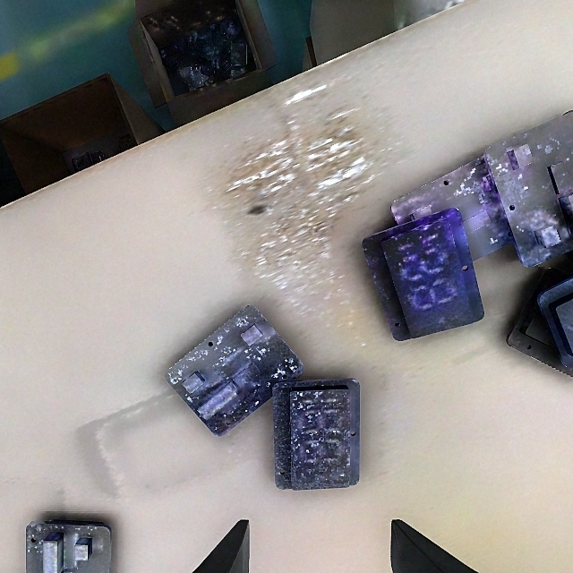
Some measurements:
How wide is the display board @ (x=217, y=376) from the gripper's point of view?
44 mm
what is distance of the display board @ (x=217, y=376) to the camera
134 mm or so.
